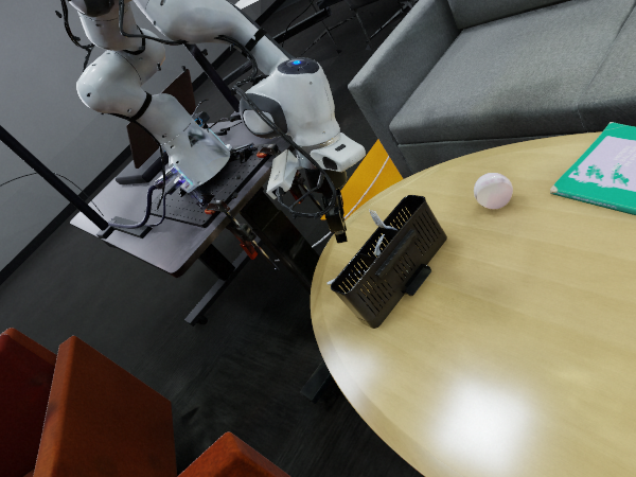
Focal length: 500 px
The additional distance from the camera to the surface at x=92, y=460, beyond the black container at x=403, y=245, is 29 cm.
The range from the camera to the surface at x=164, y=254 is 128 cm.
The range from the camera to the surface at x=626, y=276 is 77 cm.
In this image, the depth of the surface at x=247, y=48 is roughly 93 cm.
